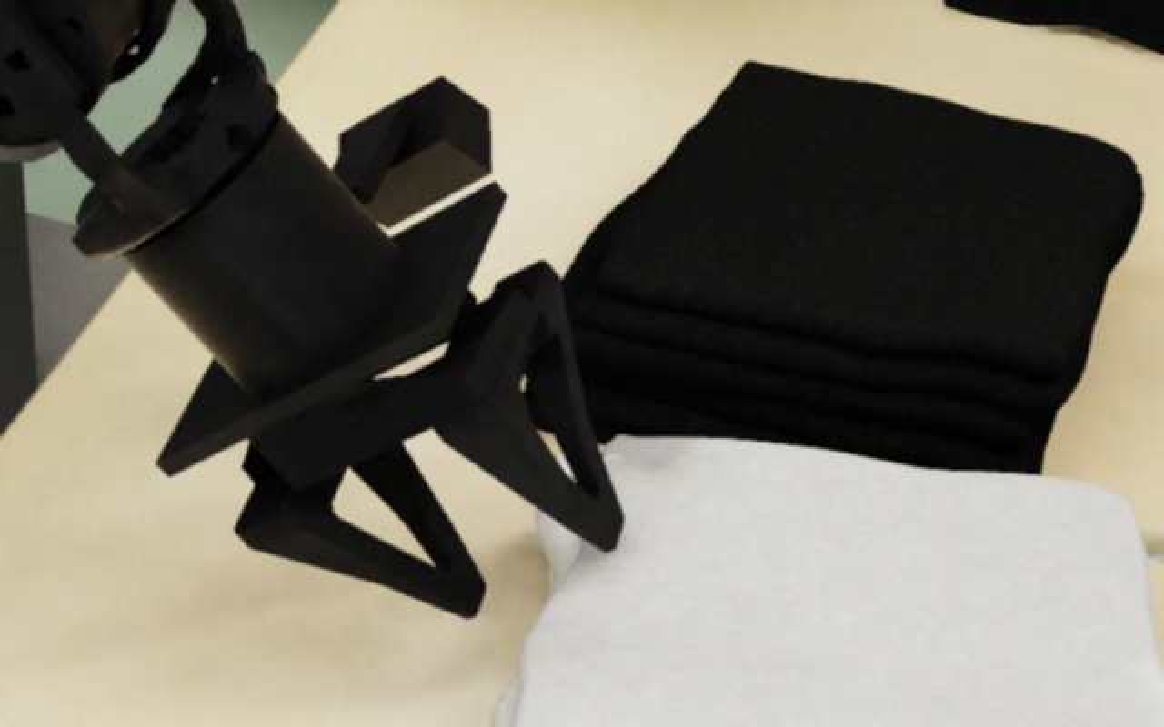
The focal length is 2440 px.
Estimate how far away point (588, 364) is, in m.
0.846
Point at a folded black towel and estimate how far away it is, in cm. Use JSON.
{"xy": [832, 257], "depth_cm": 83.4}
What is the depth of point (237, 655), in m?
0.773
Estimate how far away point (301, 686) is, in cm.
76.6
